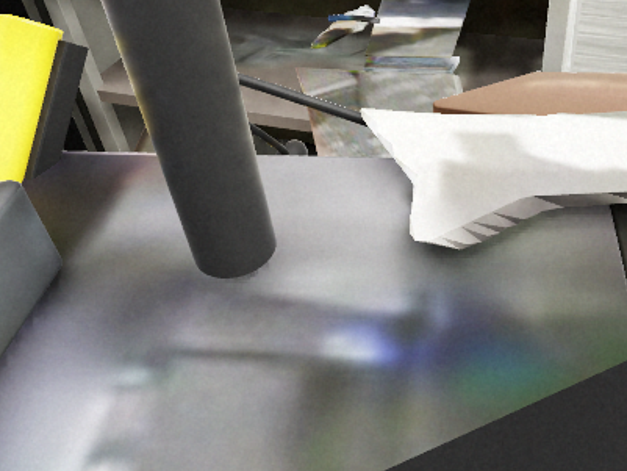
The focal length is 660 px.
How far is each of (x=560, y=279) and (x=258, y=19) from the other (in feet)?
4.85

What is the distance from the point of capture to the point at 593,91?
0.28m

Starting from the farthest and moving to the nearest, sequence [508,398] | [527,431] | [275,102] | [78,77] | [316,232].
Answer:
1. [275,102]
2. [78,77]
3. [316,232]
4. [508,398]
5. [527,431]

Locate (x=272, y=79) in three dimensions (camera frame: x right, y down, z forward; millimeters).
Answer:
(-81, -321, 1366)

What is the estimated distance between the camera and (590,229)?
23.6cm

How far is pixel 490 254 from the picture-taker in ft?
0.77

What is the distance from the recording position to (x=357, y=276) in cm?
23.6

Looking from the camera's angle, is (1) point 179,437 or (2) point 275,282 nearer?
(1) point 179,437

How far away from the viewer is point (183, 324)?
0.761ft

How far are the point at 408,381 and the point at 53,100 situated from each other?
196 millimetres

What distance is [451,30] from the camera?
1048 millimetres

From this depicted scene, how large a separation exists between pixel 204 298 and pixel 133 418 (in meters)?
0.05

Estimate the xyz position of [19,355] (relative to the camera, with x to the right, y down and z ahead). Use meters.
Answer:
(-0.093, 0.038, 0.233)

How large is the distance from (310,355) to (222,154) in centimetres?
6.9

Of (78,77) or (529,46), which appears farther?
(529,46)

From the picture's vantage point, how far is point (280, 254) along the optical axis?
0.25m

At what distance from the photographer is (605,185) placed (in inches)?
8.93
